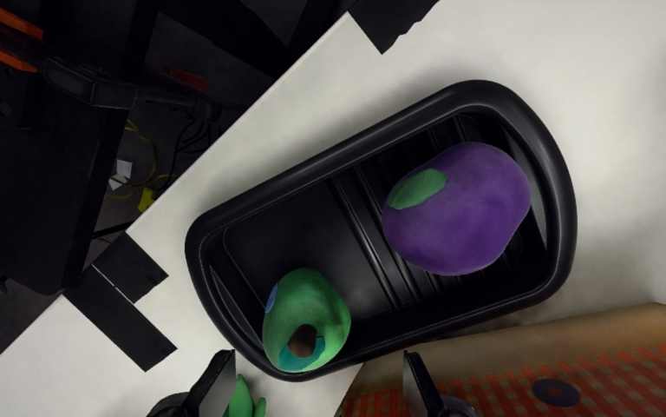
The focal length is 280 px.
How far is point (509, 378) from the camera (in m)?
0.167
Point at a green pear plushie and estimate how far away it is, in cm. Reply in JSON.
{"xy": [298, 320], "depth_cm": 15.7}
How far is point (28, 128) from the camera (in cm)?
19.9
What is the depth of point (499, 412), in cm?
14.6
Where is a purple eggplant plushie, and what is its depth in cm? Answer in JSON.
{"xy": [482, 194], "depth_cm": 13.5}
